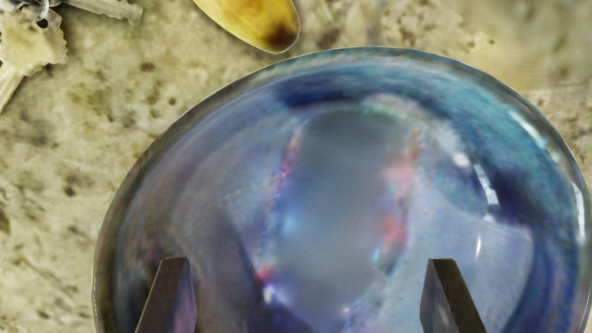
Operator: how far away is the spot at (91, 23) from the camera in this shot
(a) 92 mm
(b) 426 mm
(c) 198 mm
Robot: c
Operator: Which is nearer to us in this shot, the spot at (413, 324) or the spot at (100, 40)?
(a) the spot at (413, 324)
(b) the spot at (100, 40)
Robot: b
Operator: Estimate the distance that separates the spot at (240, 29) and the spot at (239, 56).
(a) 38 mm
(b) 56 mm
(c) 25 mm
Robot: c
